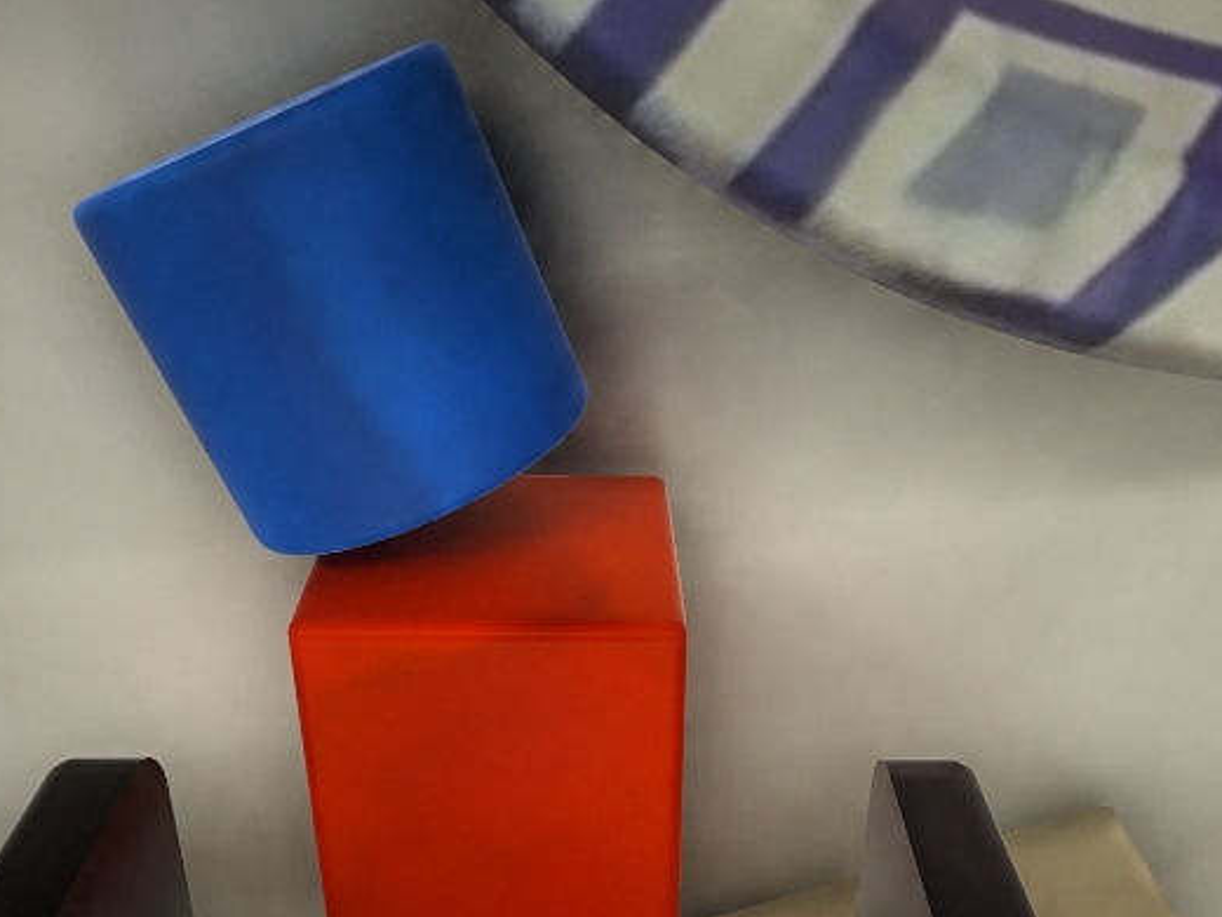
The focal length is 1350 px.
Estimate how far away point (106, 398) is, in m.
0.12
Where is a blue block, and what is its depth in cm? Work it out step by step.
Position in the image: (337, 360)
Edge pixels: (251, 118), (437, 519)
Size in the image = sqrt((437 - 251)**2 + (519 - 118)**2) = 442 px
Real size ~ 2.8 cm
Depth = focal length * real size / size in the image = 1350 * 2.8 / 442 = 8.6 cm
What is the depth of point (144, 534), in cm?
12.5
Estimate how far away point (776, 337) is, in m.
0.12
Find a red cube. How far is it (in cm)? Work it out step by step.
Position in the image: (515, 758)
Edge pixels: (299, 708), (685, 708)
Size in the image = 685 - 299 = 386 px
Real size ~ 2.8 cm
Depth = focal length * real size / size in the image = 1350 * 2.8 / 386 = 9.8 cm
